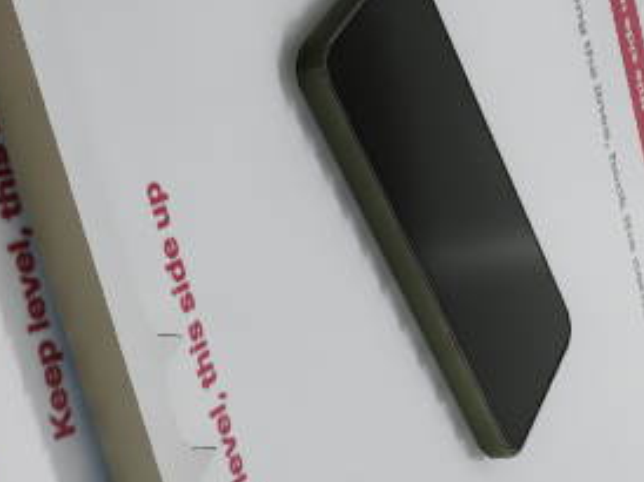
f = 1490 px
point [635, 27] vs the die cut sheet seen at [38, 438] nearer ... the die cut sheet seen at [38, 438]
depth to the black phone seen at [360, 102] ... 18.4 inches
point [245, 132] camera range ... 17.0 inches
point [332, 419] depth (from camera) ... 17.7 inches
